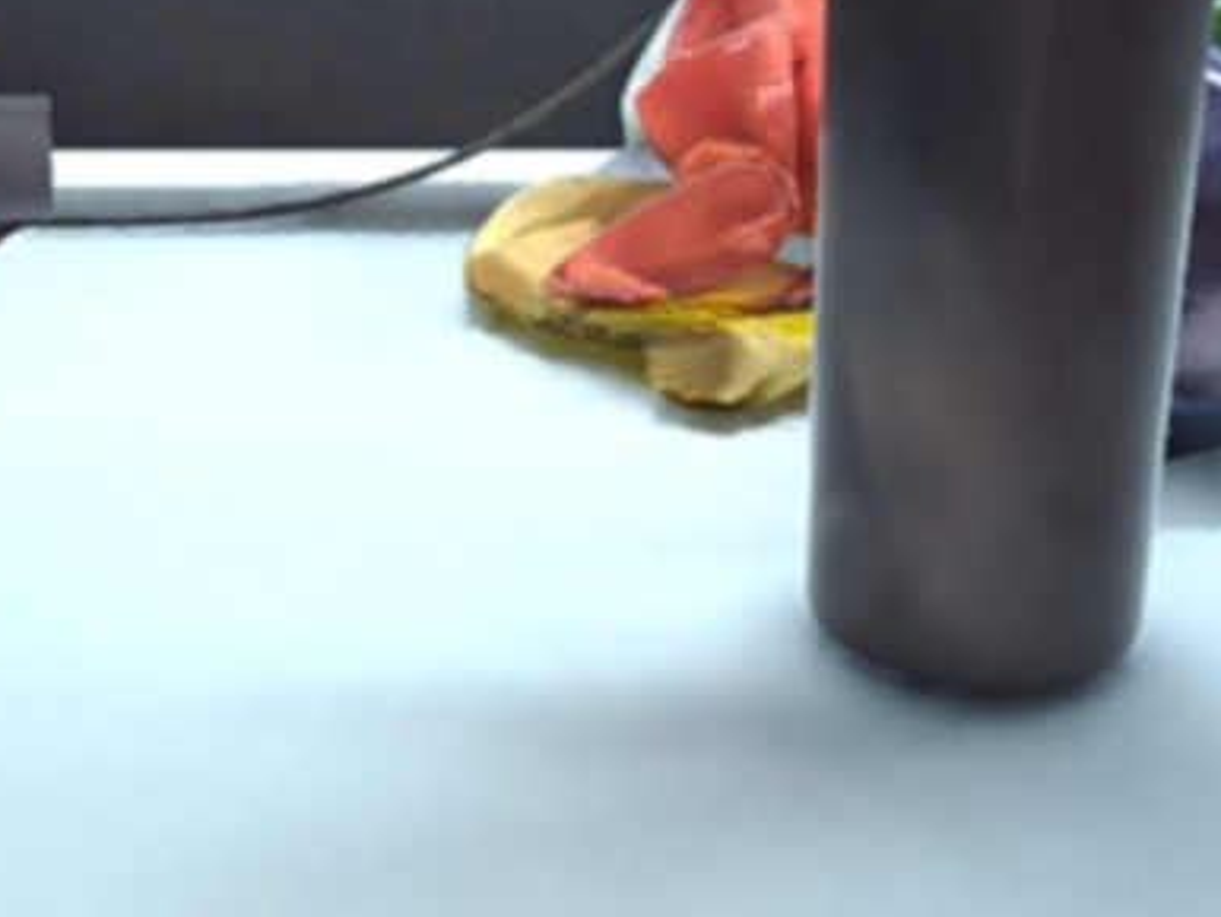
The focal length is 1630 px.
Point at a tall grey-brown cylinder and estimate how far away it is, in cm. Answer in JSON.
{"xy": [1029, 315], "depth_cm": 30.3}
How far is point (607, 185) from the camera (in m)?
0.64
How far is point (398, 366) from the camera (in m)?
0.54
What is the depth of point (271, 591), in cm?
37.7
